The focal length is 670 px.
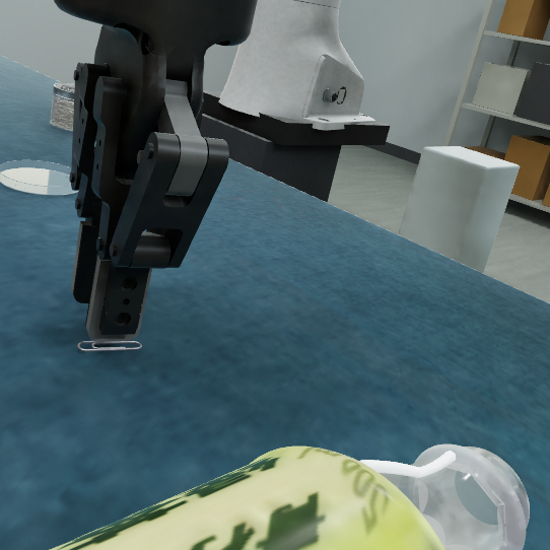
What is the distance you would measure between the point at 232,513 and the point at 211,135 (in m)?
0.767

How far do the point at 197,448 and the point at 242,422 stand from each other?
1.03 inches

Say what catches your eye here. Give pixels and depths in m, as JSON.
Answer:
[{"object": "clear round disc", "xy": [26, 170], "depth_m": 0.488}]

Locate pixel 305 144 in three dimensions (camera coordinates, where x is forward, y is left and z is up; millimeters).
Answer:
(818, -37, 159)

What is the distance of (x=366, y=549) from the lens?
132 millimetres

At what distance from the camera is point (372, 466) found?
0.165m

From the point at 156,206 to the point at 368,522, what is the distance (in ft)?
0.393

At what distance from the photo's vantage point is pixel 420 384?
13.00 inches

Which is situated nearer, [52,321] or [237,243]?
[52,321]

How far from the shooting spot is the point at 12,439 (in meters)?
0.226

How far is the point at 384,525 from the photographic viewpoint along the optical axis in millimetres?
138

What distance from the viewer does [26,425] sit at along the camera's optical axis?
0.234 m

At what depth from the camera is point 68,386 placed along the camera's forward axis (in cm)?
26.1

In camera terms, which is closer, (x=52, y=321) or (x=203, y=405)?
(x=203, y=405)

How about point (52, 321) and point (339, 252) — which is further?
point (339, 252)

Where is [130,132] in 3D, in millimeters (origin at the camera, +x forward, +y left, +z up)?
(229, 51, 50)

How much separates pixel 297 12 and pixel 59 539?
0.703 meters

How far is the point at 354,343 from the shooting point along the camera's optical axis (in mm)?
353
